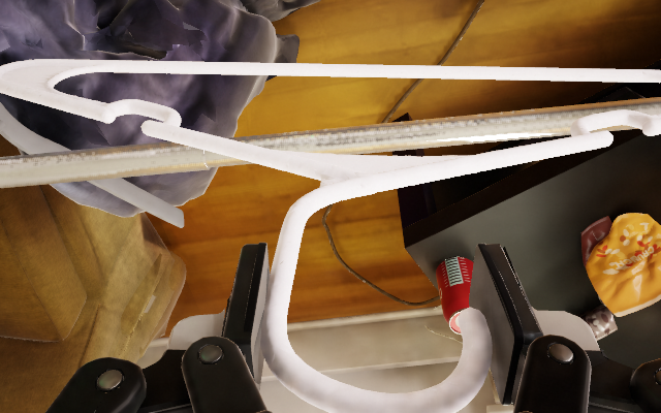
how about the orange snack bag at x=624, y=260, is it farther than 200 centimetres from the camera
(yes/no)
no
Is the surface at x=541, y=324 further back in the scene than the surface at x=483, y=162? (yes/no)
no
How far off is the grey hanger at x=126, y=189 from whoever took this picture? Reply in plain English.
The camera sees the grey hanger at x=126, y=189 at a depth of 57.2 centimetres.
In this image, is the white hanger at x=450, y=394 over 7 centimetres away from the camera? (yes/no)
yes
Give me the range from the camera to the surface at x=153, y=159. Reply in plain English.
From where the picture was taken, the surface at x=153, y=159 is about 37.5 centimetres away.
What's the distance from my viewpoint to the surface at x=489, y=193? Reply in plain English.
Measured from the camera, the surface at x=489, y=193 is 93.6 centimetres away.
delta depth the surface at x=598, y=259 vs the surface at x=610, y=113? Reply in plain English.
The additional distance from the camera to the surface at x=598, y=259, beyond the surface at x=610, y=113, is 65.3 centimetres.
